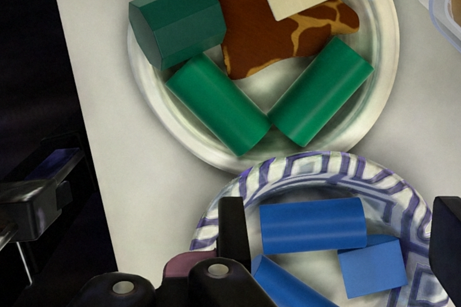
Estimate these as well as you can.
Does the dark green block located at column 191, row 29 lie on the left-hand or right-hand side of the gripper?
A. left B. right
A. left

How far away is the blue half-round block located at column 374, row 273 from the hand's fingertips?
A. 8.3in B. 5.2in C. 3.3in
A. 8.3in

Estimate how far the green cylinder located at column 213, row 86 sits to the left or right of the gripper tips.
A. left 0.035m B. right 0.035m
A. left 0.035m

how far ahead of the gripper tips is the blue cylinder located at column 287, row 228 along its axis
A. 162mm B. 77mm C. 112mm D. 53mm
A. 162mm

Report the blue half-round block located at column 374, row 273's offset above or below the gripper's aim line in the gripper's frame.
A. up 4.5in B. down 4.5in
B. down 4.5in

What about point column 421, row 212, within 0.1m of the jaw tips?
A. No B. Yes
A. No

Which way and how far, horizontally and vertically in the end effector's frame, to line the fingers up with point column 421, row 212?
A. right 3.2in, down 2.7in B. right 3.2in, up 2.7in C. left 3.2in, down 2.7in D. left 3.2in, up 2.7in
A. right 3.2in, down 2.7in

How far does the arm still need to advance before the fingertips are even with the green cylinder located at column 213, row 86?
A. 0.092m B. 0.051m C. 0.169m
C. 0.169m

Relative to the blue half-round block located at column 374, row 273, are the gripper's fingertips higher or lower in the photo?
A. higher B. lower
A. higher

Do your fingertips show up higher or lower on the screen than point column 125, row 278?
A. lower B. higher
B. higher

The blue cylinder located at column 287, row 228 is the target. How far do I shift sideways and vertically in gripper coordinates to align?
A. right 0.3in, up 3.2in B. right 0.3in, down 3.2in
B. right 0.3in, down 3.2in

